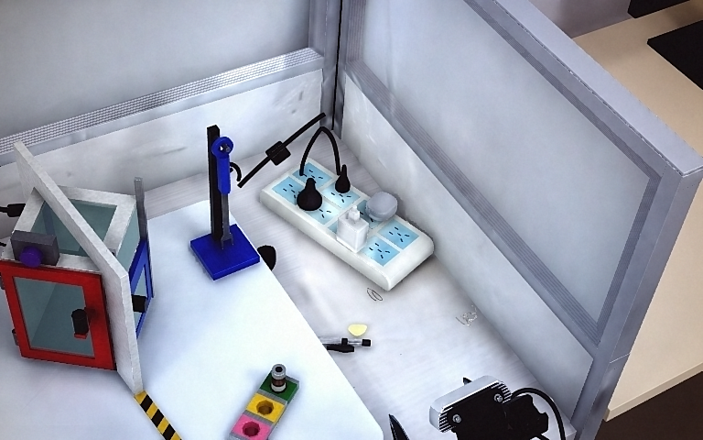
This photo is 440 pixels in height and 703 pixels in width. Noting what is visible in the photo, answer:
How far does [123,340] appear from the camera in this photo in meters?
1.18

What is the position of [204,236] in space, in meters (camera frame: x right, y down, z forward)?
(-0.189, 0.021, 1.397)

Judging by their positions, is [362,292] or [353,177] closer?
[362,292]

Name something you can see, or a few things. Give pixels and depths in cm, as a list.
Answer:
- white power strip (308,193): 148.6 cm
- vial holder (257,418): 121.0 cm
- white power adapter (349,233): 143.1 cm
- pen (343,346): 136.9 cm

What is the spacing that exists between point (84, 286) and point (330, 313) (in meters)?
0.38

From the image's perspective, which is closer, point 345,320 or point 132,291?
point 132,291

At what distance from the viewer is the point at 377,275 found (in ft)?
4.72

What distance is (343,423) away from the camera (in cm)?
122.9

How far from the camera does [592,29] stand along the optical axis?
188.3 cm

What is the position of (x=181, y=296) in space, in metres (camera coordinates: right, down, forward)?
(-0.210, 0.094, 1.342)

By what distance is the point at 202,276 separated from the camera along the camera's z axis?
1.37 metres

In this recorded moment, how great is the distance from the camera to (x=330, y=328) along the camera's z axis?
139.6 centimetres

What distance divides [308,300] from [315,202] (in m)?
0.14

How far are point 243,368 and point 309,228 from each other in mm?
279

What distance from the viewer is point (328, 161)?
1.61 metres

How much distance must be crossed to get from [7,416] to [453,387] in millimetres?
527

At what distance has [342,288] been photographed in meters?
1.45

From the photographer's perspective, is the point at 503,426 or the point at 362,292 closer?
the point at 503,426
